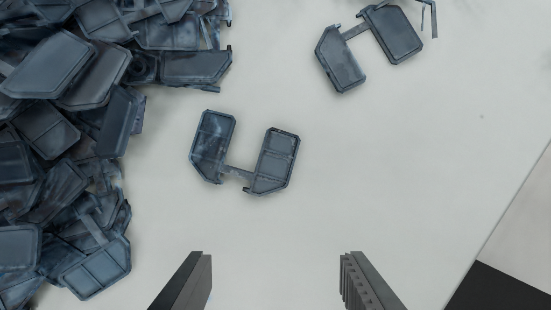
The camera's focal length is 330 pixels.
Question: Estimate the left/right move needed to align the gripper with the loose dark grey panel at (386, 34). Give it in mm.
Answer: right: 72 mm

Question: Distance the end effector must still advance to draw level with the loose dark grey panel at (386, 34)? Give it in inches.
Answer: 4.8 in

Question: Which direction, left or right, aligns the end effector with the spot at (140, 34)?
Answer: left

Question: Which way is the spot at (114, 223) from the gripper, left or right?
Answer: left

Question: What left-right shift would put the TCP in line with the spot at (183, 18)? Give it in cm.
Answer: left: 5.6 cm

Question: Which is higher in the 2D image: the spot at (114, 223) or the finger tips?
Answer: the spot at (114, 223)

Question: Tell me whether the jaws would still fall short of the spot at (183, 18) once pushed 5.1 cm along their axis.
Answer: yes

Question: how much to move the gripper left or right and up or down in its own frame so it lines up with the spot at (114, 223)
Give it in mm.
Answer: left: 96 mm, down: 12 mm

